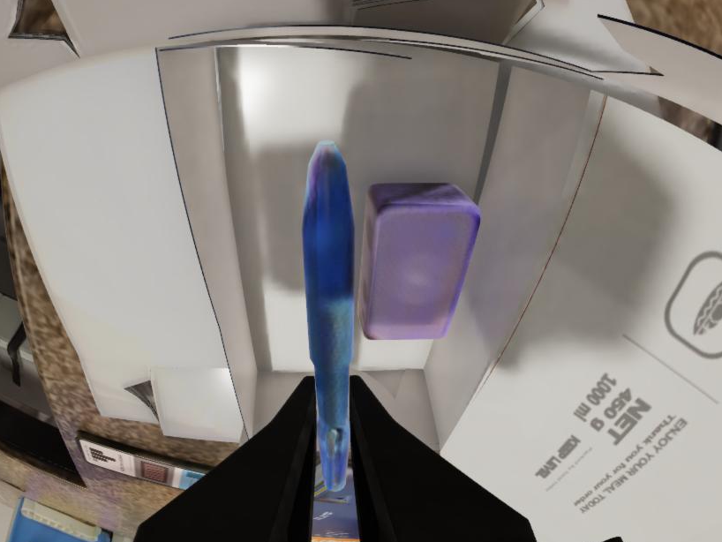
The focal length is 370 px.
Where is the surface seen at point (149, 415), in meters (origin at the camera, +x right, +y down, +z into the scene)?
(-0.148, 0.100, 0.212)

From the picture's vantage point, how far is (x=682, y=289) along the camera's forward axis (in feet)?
0.249

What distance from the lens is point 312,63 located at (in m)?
0.119

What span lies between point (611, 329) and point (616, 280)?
0.055ft

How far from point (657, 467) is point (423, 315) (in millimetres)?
119

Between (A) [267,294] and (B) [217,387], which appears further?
(B) [217,387]

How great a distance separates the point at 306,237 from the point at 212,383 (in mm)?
172

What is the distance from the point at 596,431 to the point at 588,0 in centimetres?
17.6

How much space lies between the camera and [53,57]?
0.092 m

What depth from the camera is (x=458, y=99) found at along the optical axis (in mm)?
133

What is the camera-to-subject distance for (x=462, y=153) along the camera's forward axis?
14.7cm

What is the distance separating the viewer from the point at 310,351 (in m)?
0.093

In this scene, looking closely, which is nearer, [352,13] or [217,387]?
[352,13]

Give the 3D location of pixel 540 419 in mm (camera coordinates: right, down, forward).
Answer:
(73, 58, 125)

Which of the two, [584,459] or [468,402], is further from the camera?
[468,402]

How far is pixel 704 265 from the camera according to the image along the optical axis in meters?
0.069

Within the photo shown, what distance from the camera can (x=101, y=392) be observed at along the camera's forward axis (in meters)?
0.200
